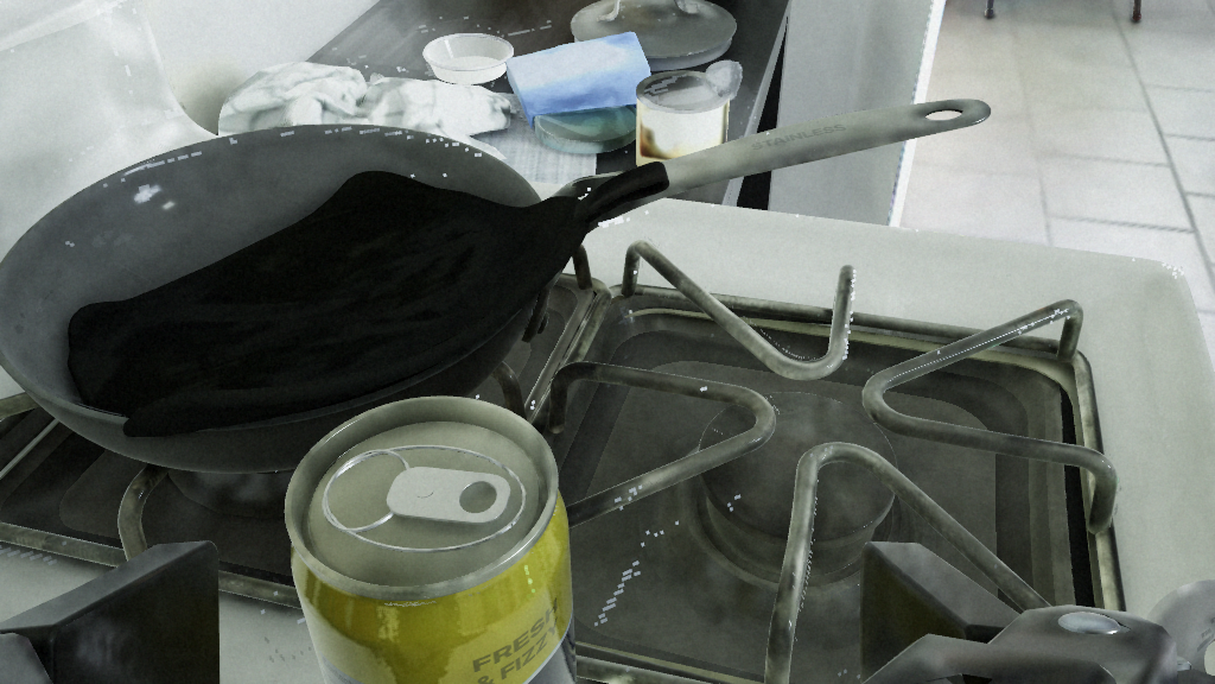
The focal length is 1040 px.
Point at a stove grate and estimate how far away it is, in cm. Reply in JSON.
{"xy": [1114, 586], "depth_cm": 36.0}
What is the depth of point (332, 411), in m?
0.322
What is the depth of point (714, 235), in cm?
53.8
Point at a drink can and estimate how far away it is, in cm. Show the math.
Location: (383, 551)
Endpoints: (290, 551), (569, 536)
Size in the image = sqrt((569 - 290)^2 + (551 - 536)^2) = 279 px
Physical size: about 5.3 cm
Depth = focal length * physical size / size in the image = 1040 * 5.3 / 279 = 19.8 cm
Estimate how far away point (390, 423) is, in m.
0.226
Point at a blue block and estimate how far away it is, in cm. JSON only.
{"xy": [622, 63], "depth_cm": 108.0}
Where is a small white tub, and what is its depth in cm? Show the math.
Location: (463, 52)
Endpoints: (424, 58), (507, 58)
Size in the image = 507 - 424 = 83 px
Physical size: about 8.7 cm
Depth = focal length * physical size / size in the image = 1040 * 8.7 / 83 = 109.0 cm
